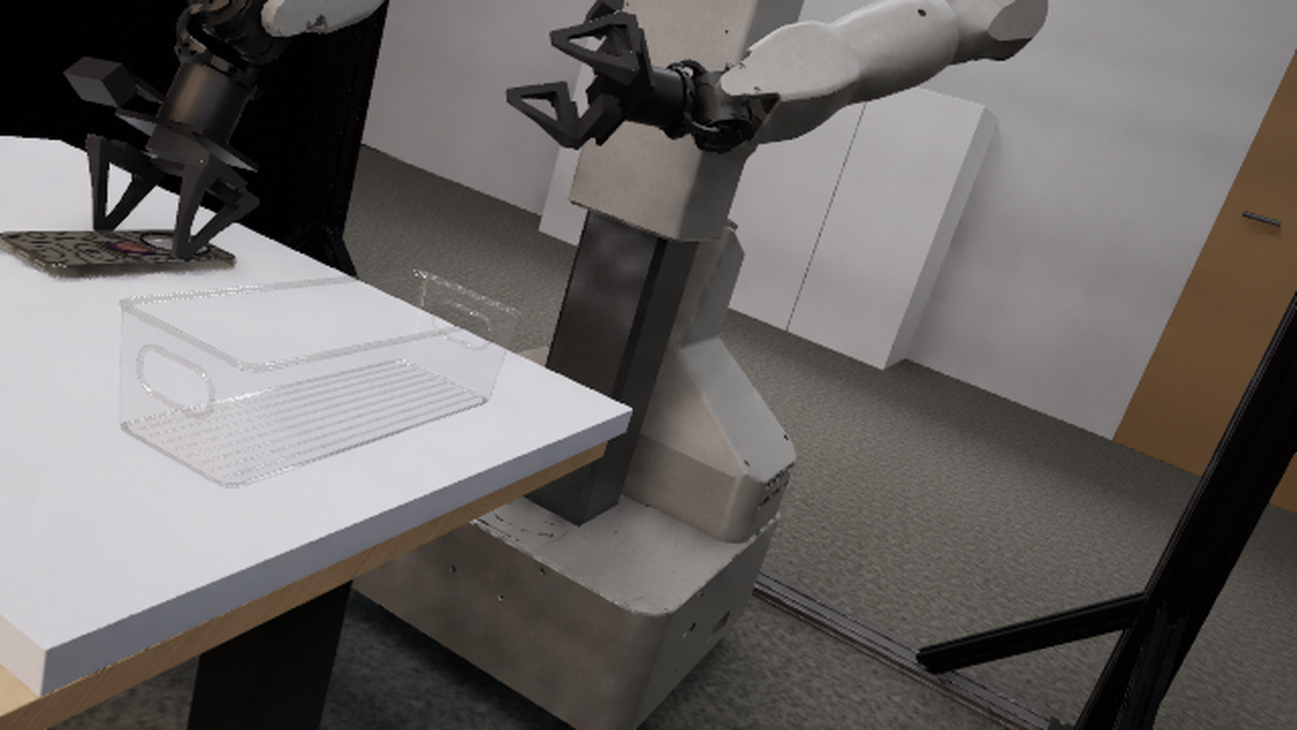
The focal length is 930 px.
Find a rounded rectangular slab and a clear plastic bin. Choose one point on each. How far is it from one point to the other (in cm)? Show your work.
Rounded rectangular slab: pixel (92, 258), depth ≈ 71.6 cm
Clear plastic bin: pixel (343, 374), depth ≈ 52.4 cm
Difference in the image plane ≈ 27.1 cm
Depth difference = 71.6 - 52.4 = 19.2 cm
Straight-line distance = √(difference in the image plane² + depth difference²) = √(27.1² + 19.2²) = 33.2 cm
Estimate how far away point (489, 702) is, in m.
1.258
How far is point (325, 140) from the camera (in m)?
2.090
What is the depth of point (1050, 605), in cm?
210.1
